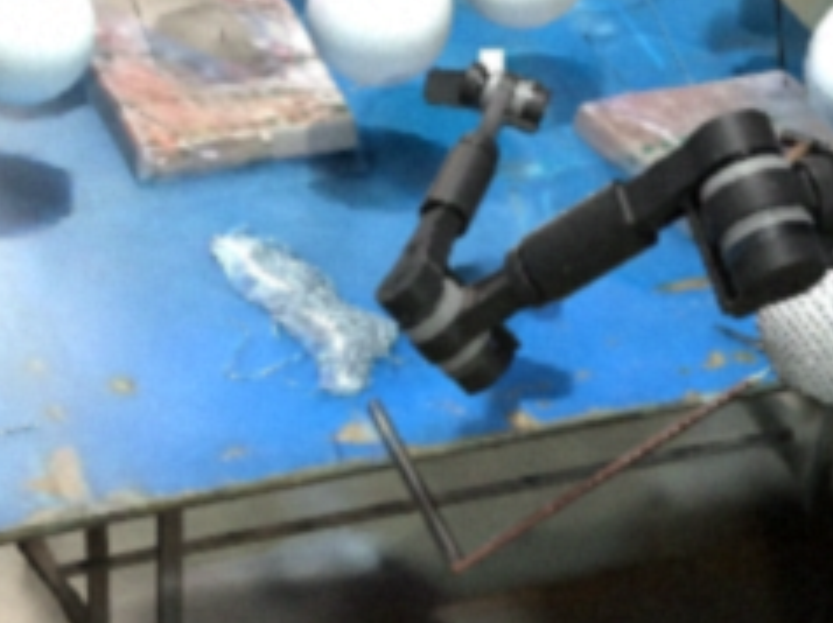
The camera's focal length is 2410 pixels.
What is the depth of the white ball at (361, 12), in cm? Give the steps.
Actual size: about 19.6 cm
Edges: (304, 12), (450, 12)
Size in the image = 450 - 304 = 146 px
Depth = focal length * actual size / size in the image = 2410 * 19.6 / 146 = 323.5 cm
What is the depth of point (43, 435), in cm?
297.3
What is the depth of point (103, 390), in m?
3.051
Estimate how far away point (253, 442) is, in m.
2.977
